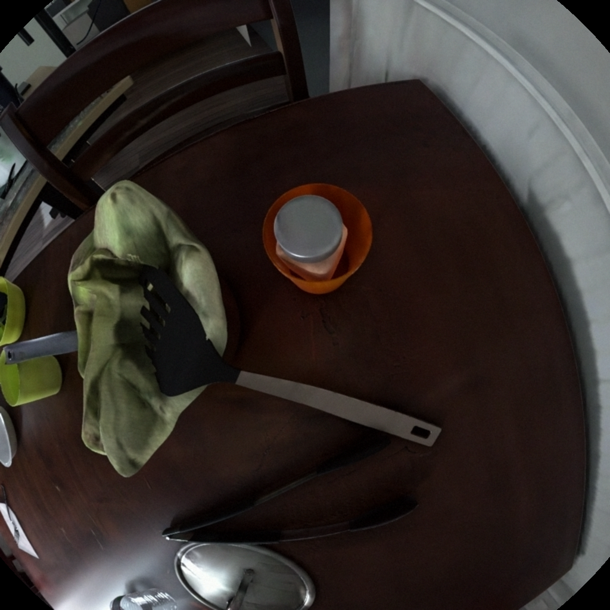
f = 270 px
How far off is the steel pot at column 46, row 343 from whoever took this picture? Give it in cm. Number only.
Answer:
19.2
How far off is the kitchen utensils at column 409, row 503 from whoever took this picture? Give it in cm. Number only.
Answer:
21.4
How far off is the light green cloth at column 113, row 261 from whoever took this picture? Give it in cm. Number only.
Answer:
18.7
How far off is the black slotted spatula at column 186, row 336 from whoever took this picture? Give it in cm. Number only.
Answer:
16.1
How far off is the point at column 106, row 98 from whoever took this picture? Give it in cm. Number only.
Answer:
34.2
